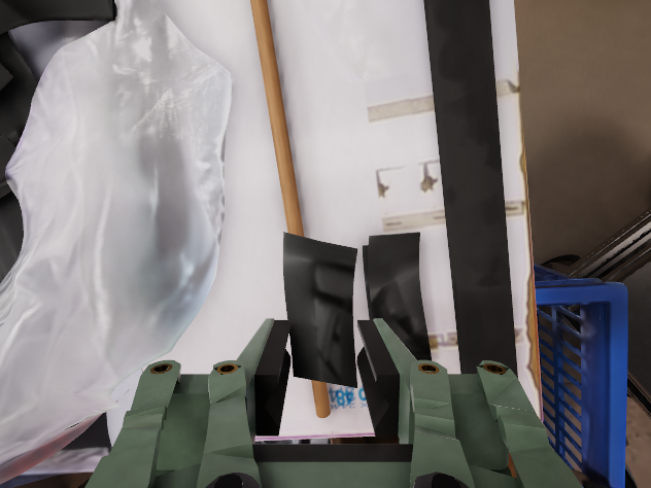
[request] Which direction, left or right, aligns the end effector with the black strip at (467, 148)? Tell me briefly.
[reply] Looks like right.
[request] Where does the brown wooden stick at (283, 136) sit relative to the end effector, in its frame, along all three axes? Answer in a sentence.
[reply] Move 25 millimeters to the left, 109 millimeters up and 68 millimeters forward.
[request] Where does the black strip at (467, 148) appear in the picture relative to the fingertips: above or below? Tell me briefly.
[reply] In the picture, the black strip at (467, 148) is above the fingertips.
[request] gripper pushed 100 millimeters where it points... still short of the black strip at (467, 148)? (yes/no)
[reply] no
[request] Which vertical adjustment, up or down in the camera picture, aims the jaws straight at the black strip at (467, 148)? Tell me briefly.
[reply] Should be up.
